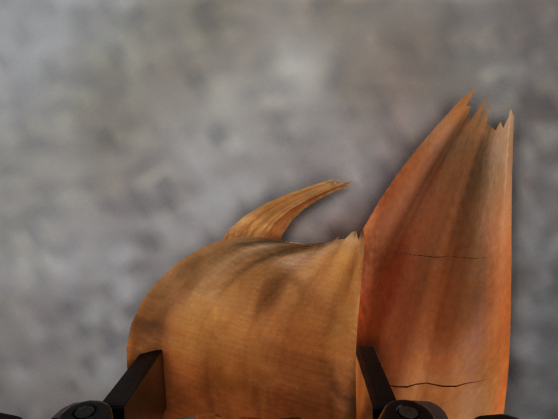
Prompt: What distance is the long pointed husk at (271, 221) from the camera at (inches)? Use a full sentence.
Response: The estimated depth of the long pointed husk at (271, 221) from the camera is 6.7 inches.

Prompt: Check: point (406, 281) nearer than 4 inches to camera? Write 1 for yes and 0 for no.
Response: 0

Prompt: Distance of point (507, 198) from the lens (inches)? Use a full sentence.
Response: Point (507, 198) is at a depth of 6.3 inches.

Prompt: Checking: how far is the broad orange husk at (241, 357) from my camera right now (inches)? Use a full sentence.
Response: From the viewpoint of this photo, the broad orange husk at (241, 357) is 5.7 inches away.

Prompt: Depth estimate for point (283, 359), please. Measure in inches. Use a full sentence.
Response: Point (283, 359) is at a depth of 5.6 inches.

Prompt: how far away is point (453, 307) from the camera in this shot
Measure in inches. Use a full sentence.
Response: Judging by eye, point (453, 307) is 6.1 inches from the camera.

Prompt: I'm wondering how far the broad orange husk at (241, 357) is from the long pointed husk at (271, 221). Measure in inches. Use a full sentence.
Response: The broad orange husk at (241, 357) lies at a distance from the long pointed husk at (271, 221) of about 2.0 inches.

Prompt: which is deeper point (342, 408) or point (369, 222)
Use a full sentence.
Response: Seen from the camera, of point (342, 408) and point (369, 222) the further one is point (369, 222).

